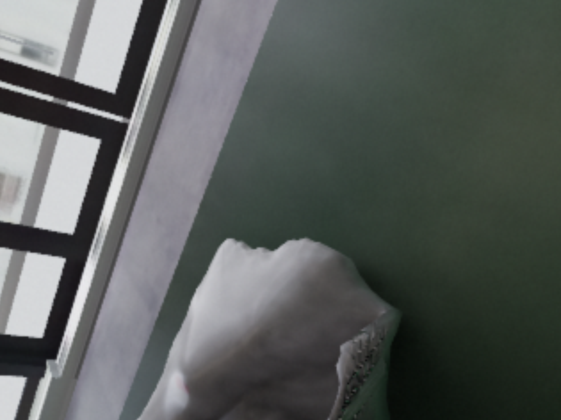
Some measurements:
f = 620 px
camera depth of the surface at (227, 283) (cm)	26.9
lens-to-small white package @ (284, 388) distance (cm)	21.8
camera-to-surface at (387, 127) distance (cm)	30.0
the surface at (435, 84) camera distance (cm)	28.1
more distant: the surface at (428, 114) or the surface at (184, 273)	surface at (184, 273)
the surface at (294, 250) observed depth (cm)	24.1
